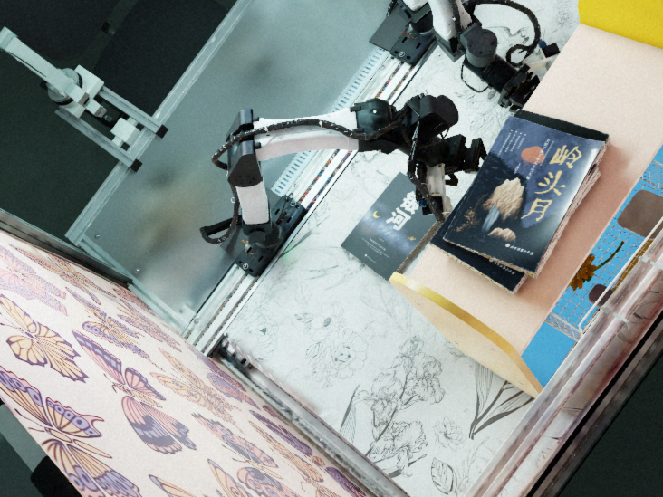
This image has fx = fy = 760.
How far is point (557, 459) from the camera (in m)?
1.435
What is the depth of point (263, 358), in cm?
167.2
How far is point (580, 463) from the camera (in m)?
1.399
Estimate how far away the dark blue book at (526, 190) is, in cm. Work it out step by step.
Physical span ≈ 21.2 cm
Endpoints: (490, 259), (558, 130)
Span in pixels = √((558 - 490)² + (259 - 130)²) = 146 px
Distance = focal length × physical span / span in pixels = 760 × 21.2 / 146 = 110.4 cm
